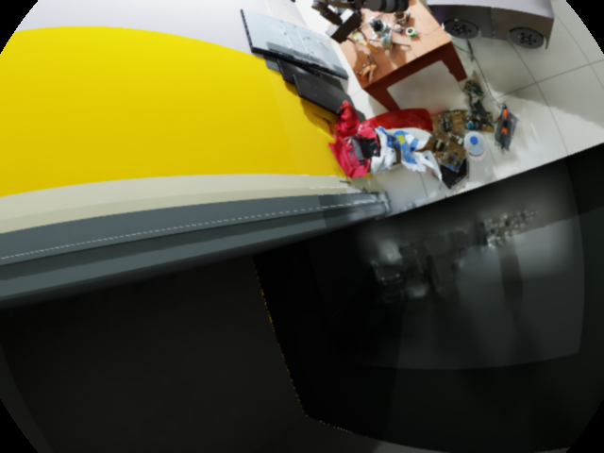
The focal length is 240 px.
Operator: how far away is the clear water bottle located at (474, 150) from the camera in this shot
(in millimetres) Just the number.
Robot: 702
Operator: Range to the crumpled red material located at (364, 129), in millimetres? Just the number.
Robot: 1091
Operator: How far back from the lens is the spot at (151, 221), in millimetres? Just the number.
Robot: 446
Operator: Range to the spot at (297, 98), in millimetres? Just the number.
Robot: 1034
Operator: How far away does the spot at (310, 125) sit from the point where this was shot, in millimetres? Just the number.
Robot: 1045
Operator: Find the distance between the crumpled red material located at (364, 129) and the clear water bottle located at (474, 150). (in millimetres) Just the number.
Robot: 548
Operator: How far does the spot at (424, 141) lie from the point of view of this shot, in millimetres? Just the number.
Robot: 959
